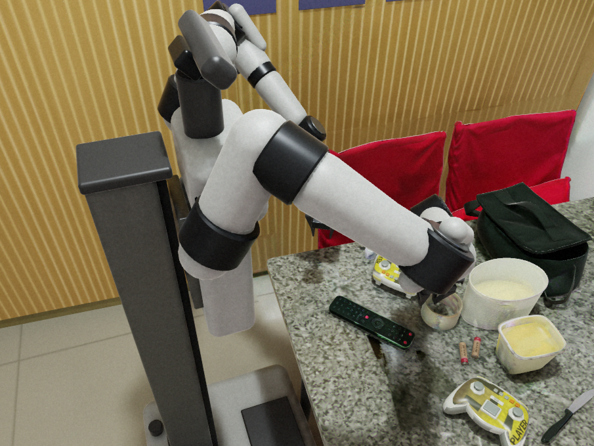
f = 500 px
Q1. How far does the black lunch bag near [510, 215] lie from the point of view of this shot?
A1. Estimated at 1.24 metres.

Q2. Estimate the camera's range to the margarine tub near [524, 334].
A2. 1.05 metres from the camera.

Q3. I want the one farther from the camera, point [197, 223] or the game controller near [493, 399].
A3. Farther: the game controller near [493, 399]

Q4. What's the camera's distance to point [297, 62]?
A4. Around 1.57 metres.

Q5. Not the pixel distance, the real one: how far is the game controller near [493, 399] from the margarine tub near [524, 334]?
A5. It's about 0.17 metres.

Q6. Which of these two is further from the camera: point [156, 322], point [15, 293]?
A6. It would be point [15, 293].

